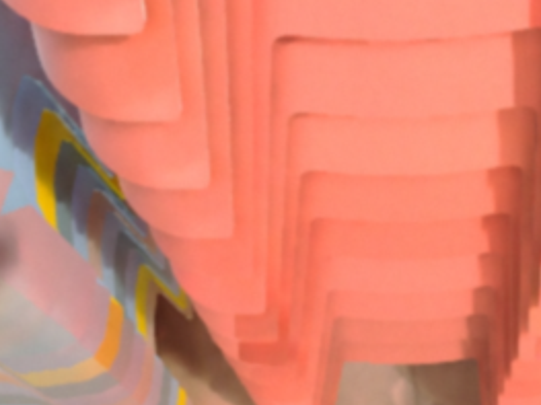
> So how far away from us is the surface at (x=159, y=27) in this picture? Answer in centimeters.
39.9 cm.
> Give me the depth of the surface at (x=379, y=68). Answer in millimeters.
480 mm.
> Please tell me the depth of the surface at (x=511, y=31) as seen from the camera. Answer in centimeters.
45.8 cm.
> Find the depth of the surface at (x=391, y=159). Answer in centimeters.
56.3 cm.
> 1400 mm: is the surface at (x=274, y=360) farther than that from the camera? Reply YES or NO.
NO.
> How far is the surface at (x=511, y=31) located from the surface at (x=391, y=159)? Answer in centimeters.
12.6 cm.
